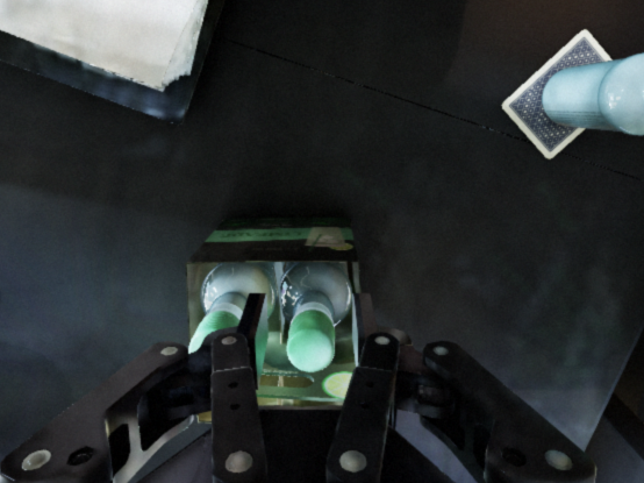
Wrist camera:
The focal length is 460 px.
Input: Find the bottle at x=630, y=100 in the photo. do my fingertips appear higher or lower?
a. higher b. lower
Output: b
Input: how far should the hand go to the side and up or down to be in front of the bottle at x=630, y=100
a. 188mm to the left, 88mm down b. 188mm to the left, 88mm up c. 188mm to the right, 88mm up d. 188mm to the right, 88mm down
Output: c
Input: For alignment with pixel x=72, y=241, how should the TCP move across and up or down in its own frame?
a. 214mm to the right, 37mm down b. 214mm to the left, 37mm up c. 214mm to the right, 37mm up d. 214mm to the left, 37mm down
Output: d
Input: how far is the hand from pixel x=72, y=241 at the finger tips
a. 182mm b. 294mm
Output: b
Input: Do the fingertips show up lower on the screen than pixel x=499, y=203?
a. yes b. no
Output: a
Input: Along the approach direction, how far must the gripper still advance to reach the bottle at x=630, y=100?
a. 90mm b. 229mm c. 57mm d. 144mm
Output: a
